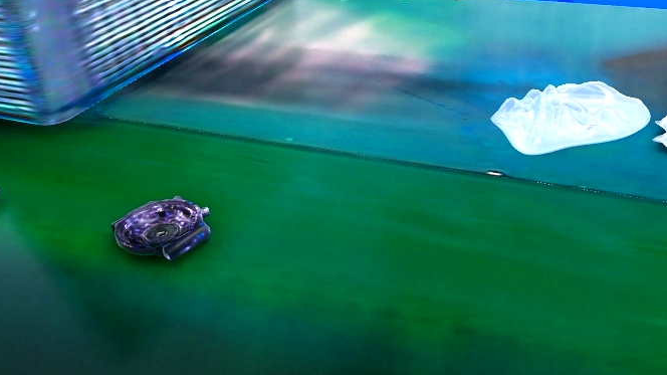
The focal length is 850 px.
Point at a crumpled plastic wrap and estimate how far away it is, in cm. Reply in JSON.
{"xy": [574, 118], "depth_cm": 49.8}
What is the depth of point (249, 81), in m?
0.624
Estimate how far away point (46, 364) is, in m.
0.371
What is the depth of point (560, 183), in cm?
47.2
